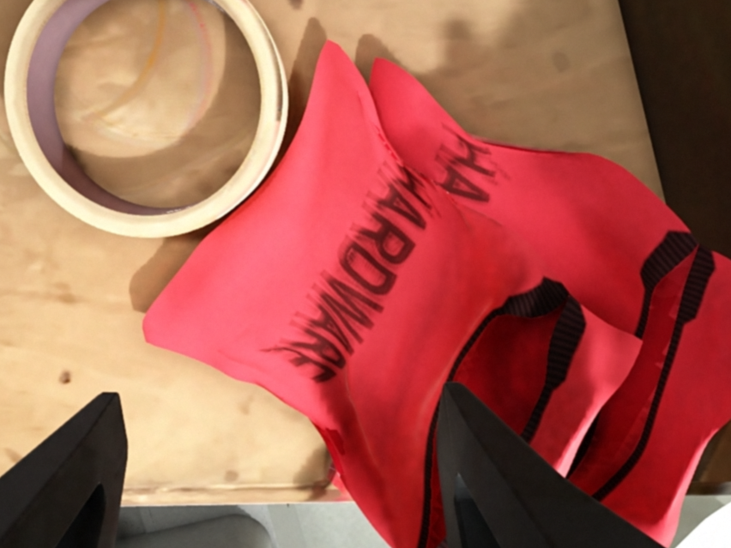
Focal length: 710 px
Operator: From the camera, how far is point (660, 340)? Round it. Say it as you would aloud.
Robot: eight inches
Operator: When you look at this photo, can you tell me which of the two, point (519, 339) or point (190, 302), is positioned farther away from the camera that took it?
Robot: point (190, 302)
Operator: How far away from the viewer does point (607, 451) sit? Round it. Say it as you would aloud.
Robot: nine inches
